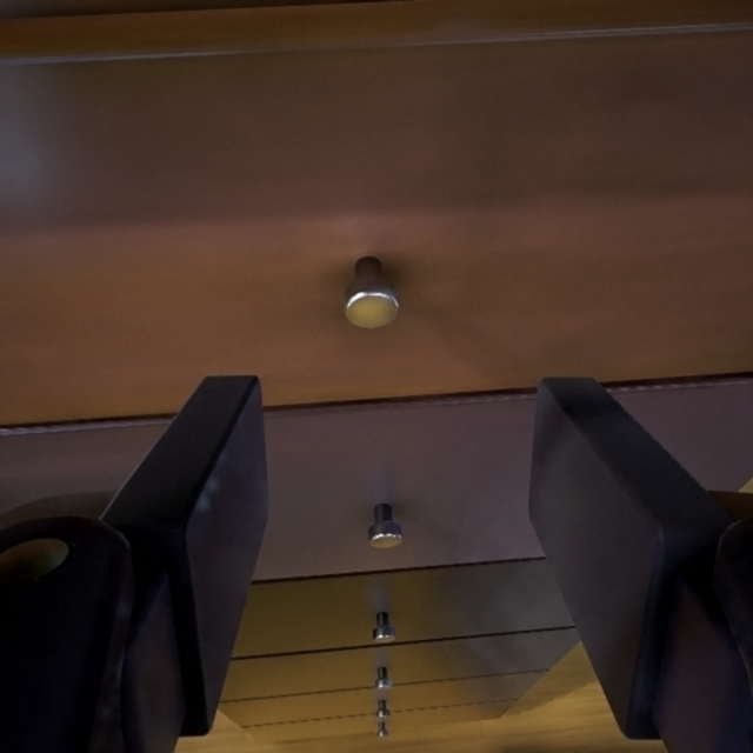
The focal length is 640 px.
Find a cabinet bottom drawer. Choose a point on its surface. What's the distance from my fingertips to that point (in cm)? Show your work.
Where the fingertips would meet: at (399, 442), depth ≈ 8.8 cm
Cabinet bottom drawer: at (459, 714), depth ≈ 87.3 cm
Forward = object depth − fingertip depth = 87.3 − 8.8 = 78.5 cm
Right of the fingertips ≈ 11.0 cm
Down from the fingertips ≈ 45.2 cm
Straight-line distance = √(forward² + right² + down²) = √(78.5² + 11.0² + 45.2²) = 91.2 cm
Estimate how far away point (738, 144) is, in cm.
14.7
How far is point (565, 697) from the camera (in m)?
1.04
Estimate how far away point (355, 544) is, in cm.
32.8
